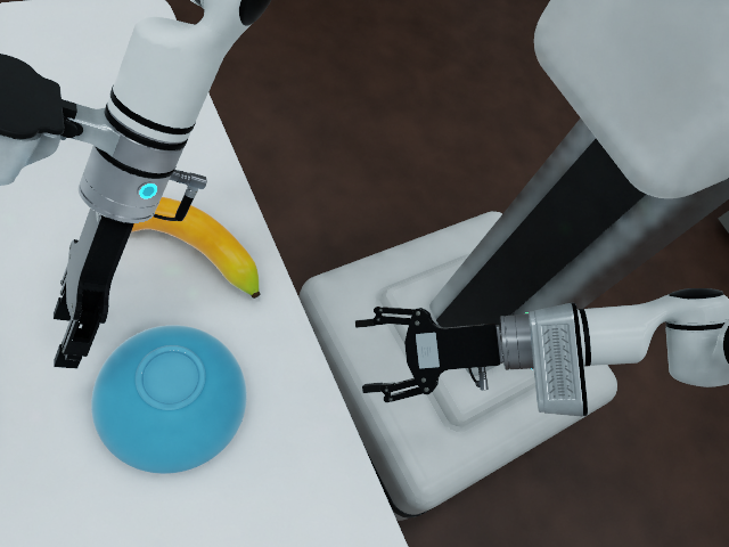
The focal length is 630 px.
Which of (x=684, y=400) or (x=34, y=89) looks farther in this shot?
(x=684, y=400)

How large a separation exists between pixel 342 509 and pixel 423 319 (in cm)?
20.7

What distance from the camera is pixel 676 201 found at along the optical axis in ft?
2.27

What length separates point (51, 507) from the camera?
0.56 m

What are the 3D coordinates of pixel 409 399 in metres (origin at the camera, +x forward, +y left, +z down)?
(1.176, -0.084, 0.236)

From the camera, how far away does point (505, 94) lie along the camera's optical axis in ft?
6.86

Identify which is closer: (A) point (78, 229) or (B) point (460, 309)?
(A) point (78, 229)

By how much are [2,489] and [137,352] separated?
6.41 inches

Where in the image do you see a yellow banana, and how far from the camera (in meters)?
[243,267], 0.675 meters

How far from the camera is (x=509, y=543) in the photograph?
1404 millimetres

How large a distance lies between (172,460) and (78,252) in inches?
8.24

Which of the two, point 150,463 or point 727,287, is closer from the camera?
point 150,463

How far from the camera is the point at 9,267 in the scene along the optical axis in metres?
0.65

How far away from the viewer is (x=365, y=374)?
1.18 metres

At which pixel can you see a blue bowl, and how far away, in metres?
(183, 396), 0.567 metres

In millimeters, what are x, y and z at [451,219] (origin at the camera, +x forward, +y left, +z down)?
(1787, -248, -154)

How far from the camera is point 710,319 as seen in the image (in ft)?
1.91

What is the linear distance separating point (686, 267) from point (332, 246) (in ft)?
3.66

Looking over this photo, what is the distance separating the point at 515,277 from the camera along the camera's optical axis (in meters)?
0.97
